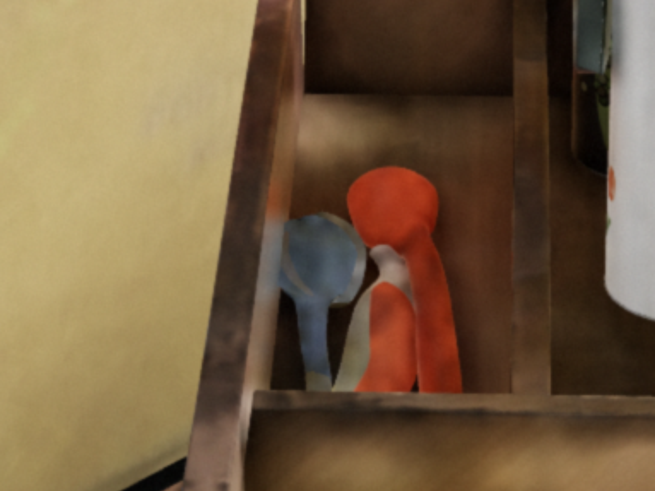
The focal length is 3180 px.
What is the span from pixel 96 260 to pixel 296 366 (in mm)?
392

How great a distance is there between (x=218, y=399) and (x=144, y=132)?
0.480m

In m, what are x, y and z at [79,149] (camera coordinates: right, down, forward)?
(-0.089, -0.034, 1.140)

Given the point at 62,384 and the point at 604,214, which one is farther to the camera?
the point at 62,384

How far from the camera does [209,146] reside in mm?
1194

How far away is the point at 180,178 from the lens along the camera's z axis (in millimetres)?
1188

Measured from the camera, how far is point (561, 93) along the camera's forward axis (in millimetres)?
908

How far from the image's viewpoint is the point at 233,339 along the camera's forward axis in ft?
2.341

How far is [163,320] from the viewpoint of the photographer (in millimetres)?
1211

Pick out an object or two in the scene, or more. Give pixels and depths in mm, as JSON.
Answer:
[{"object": "blue-grey spoon", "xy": [317, 252], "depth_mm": 823}, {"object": "orange plastic spoon", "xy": [395, 206], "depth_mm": 829}]

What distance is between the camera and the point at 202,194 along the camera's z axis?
1202mm

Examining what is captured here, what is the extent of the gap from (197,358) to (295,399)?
54.7 cm

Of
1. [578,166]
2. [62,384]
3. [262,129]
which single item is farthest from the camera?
[62,384]

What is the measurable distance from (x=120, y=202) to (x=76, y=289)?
0.118 ft

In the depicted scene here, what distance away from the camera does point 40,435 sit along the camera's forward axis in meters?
1.177

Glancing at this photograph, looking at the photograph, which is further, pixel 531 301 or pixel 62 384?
pixel 62 384

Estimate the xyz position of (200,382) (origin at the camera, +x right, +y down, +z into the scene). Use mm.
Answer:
(-28, 30, 698)

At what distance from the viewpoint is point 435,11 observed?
0.897m
